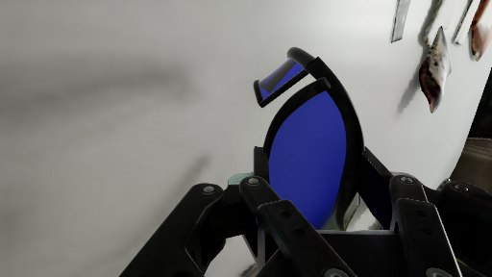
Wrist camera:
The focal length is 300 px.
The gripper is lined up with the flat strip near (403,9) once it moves 149 millimetres to the right and 87 millimetres up.
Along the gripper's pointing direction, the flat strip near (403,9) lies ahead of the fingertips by 229 millimetres.
